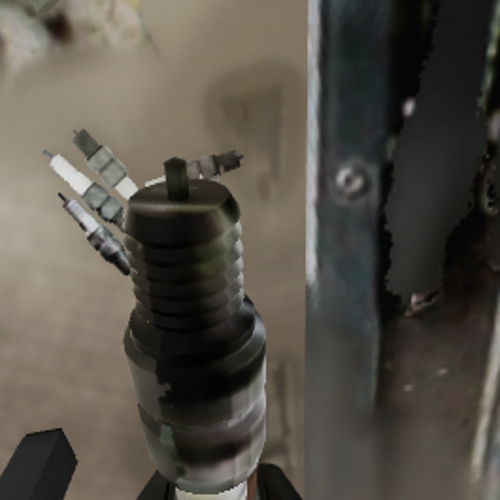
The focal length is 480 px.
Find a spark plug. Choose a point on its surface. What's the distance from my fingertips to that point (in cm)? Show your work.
Where the fingertips would meet: pixel (214, 491), depth: about 9.8 cm
Spark plug: pixel (199, 282), depth: about 5.1 cm
Forward = object depth - fingertip depth = 5.1 - 9.8 = -4.7 cm
Right of the fingertips: about -0.3 cm
Down from the fingertips: about -3.8 cm
Total distance = sqrt(forward^2 + right^2 + down^2) = sqrt((-4.7)^2 + (-0.3)^2 + (-3.8)^2) = 6.1 cm
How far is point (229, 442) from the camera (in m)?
0.063
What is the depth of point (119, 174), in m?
0.337
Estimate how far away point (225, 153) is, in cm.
33.1
